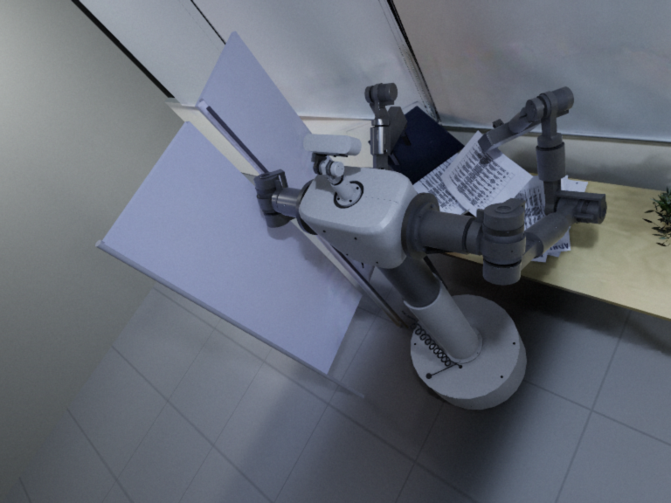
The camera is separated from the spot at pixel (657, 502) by 5 ft.
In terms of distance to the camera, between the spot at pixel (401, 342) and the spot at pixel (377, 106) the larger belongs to the spot at pixel (401, 342).
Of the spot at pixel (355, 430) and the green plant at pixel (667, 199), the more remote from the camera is the spot at pixel (355, 430).
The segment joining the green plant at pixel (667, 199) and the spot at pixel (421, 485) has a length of 5 ft.
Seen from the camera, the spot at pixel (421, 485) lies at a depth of 7 ft.
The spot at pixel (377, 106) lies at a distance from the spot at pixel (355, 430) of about 6 ft.
